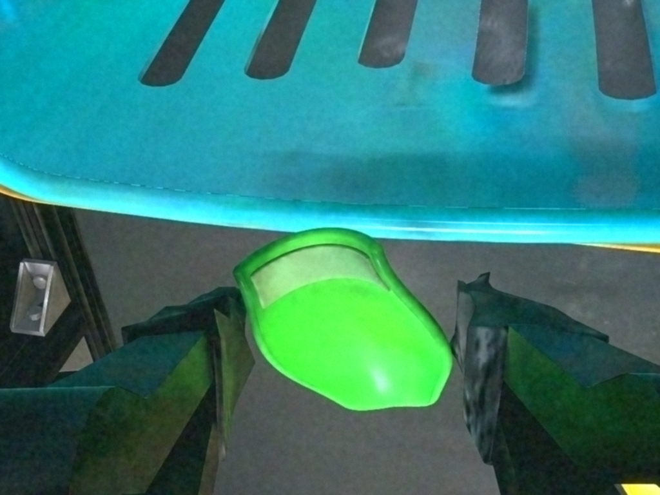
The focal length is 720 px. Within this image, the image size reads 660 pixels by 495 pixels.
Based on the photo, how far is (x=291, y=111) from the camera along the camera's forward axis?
7.82 inches

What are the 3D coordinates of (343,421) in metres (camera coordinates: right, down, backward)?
(0.008, 0.104, -0.431)

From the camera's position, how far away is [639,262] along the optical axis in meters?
0.317

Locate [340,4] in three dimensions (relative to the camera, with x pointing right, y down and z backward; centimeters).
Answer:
(0.3, -7.8, -23.2)

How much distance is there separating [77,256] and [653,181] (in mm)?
310

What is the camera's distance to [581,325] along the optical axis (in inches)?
4.10

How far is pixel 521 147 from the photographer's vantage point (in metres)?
0.176

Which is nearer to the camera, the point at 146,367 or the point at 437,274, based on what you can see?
the point at 146,367

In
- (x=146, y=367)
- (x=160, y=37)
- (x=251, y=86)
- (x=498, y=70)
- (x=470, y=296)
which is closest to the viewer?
(x=146, y=367)

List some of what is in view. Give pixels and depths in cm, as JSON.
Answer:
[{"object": "green husk leaf", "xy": [310, 285], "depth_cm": 12.6}]

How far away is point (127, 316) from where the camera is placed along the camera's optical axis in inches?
16.40

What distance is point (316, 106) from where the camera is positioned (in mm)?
199

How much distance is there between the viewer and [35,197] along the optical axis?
0.630 feet

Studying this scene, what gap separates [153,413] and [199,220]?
104mm

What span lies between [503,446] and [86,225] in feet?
1.030

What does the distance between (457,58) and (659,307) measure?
0.614 ft

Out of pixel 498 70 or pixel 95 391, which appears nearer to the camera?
pixel 95 391

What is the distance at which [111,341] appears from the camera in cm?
42.8
